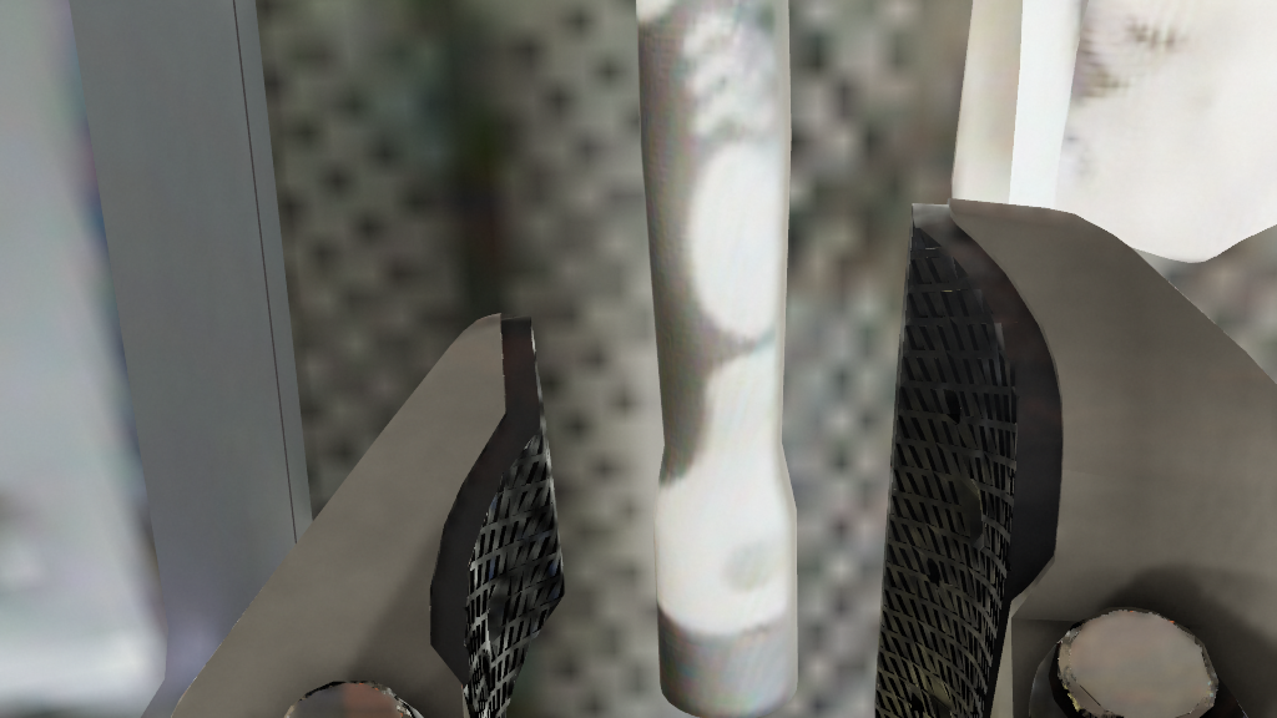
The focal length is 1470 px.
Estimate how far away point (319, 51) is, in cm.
14.7
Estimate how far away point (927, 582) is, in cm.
11.4
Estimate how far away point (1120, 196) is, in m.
0.14
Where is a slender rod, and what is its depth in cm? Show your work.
Position in the image: (741, 623)
Endpoints: (657, 359), (784, 357)
Size in pixels = √((784 − 657)² + (359 − 357)²) = 127 px
Physical size ≈ 1.2 cm
Distance from the camera = focal length × physical size ÷ size in pixels = 1470 × 1.2 ÷ 127 = 13.9 cm
